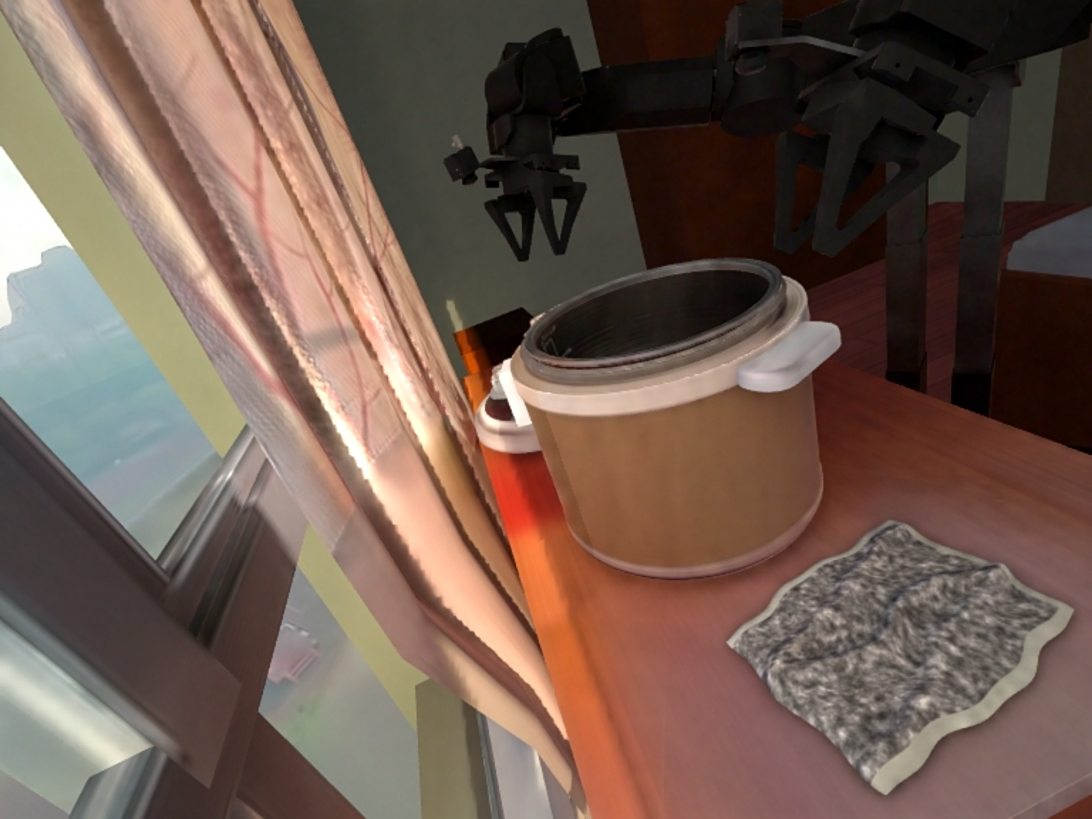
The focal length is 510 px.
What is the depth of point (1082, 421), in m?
1.33
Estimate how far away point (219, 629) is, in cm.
33.2
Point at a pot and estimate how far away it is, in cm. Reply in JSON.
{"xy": [634, 312], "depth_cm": 59.8}
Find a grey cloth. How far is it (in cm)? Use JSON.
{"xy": [853, 673], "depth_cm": 35.4}
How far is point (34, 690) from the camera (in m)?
0.22
